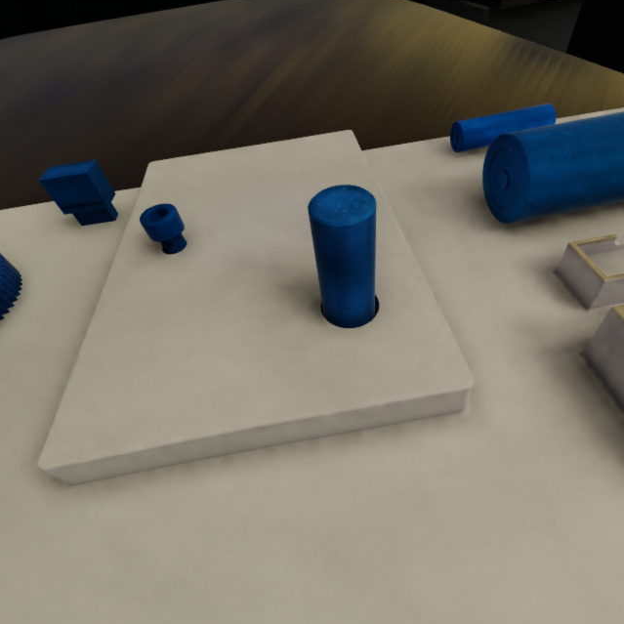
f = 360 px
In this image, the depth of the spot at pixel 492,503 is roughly 82mm.
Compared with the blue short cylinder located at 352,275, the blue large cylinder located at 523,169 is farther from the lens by 33mm.
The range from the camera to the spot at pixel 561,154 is 117mm.
